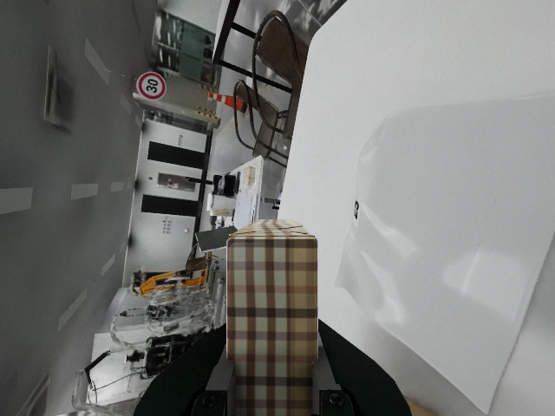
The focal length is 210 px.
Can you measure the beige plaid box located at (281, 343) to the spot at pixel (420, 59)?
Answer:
379mm
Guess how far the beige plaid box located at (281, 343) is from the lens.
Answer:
68mm
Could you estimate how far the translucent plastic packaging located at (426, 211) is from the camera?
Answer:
252mm
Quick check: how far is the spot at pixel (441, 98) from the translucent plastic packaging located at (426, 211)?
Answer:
137mm
